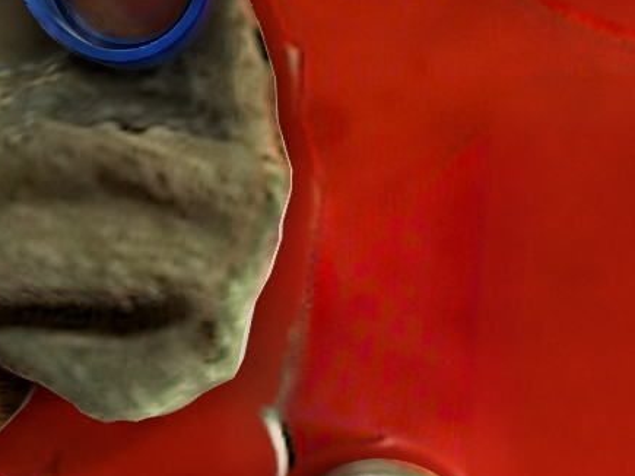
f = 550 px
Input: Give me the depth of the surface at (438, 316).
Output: The camera's distance to the surface at (438, 316) comes out to 142 millimeters.
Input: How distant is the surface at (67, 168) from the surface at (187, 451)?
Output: From the surface at (187, 451) to the surface at (67, 168) it is 81 millimeters.
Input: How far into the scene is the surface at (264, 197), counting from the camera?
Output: The estimated depth of the surface at (264, 197) from the camera is 124 millimeters.
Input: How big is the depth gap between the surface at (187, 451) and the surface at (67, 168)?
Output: The camera's distance to the surface at (187, 451) is greater than its distance to the surface at (67, 168) by 35 millimeters.
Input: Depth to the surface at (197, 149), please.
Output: The distance from the camera to the surface at (197, 149) is 121 millimeters.
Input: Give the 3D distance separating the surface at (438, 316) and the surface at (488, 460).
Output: Measured in 3D, the distance from the surface at (438, 316) to the surface at (488, 460) is 43 millimeters.
